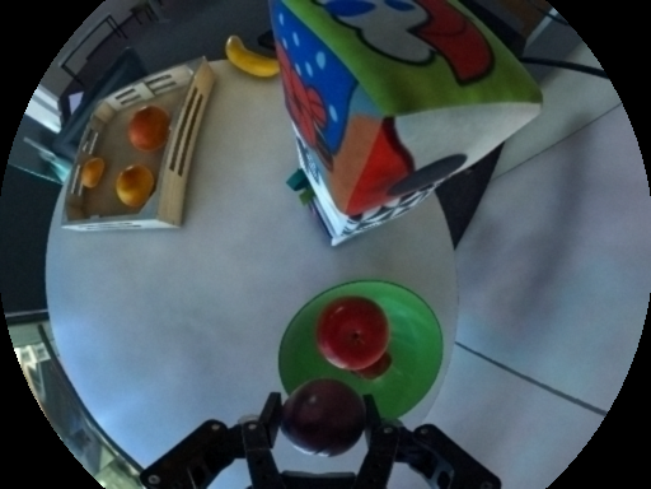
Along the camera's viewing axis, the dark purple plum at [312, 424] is 0.09m out.
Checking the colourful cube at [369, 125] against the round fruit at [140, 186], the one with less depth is the colourful cube.
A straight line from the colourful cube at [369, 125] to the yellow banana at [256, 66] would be 0.36m long.
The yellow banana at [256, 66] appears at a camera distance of 0.27m.
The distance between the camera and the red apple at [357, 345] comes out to 0.18m.
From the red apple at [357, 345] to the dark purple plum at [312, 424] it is 0.10m.
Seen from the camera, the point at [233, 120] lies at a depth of 0.29m.
